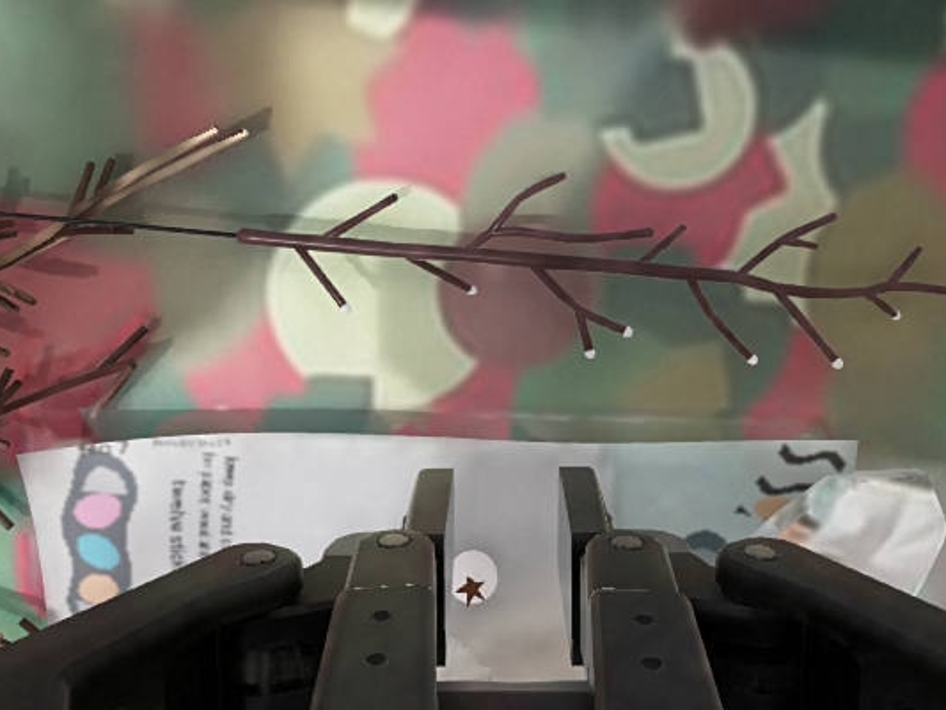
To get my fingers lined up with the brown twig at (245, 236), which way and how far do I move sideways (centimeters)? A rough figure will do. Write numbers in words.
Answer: Left six centimetres.
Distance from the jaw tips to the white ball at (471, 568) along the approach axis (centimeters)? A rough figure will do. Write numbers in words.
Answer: Four centimetres.
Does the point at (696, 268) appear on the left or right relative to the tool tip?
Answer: Right.
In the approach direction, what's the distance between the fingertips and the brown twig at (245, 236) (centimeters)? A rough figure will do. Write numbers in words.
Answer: Four centimetres.
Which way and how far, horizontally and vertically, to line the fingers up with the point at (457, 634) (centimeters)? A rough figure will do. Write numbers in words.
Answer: Left one centimetre / down five centimetres.
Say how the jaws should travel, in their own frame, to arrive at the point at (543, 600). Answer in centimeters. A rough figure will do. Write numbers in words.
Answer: Right one centimetre / down four centimetres / forward five centimetres.
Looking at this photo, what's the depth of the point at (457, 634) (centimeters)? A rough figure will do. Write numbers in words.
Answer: Twenty-two centimetres.
